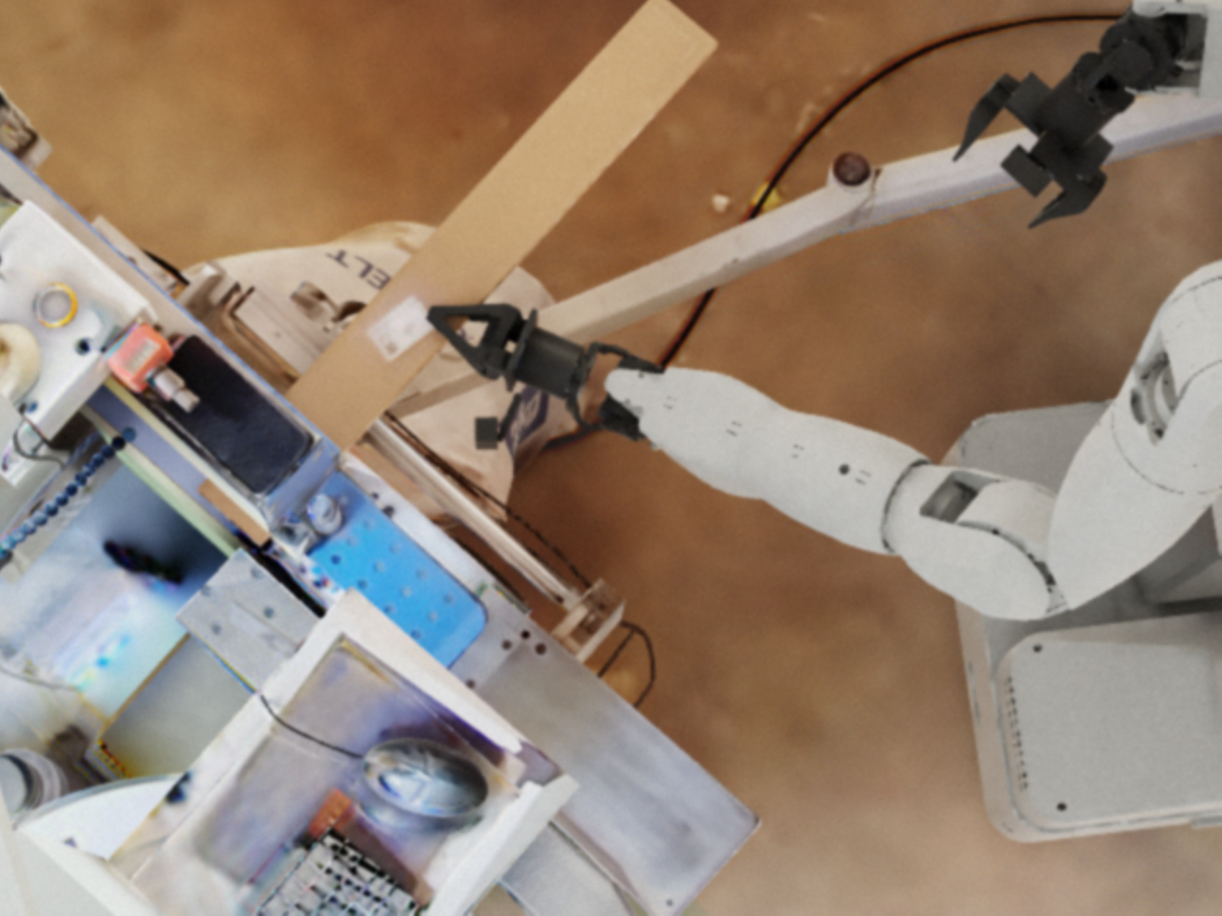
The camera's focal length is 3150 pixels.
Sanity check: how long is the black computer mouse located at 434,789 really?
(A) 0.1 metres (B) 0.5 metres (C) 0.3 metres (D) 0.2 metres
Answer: A
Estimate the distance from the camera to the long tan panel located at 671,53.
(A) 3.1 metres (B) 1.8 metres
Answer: A
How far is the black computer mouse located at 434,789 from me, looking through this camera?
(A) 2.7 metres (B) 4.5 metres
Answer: A
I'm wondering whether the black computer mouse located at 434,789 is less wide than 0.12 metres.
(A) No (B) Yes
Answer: B
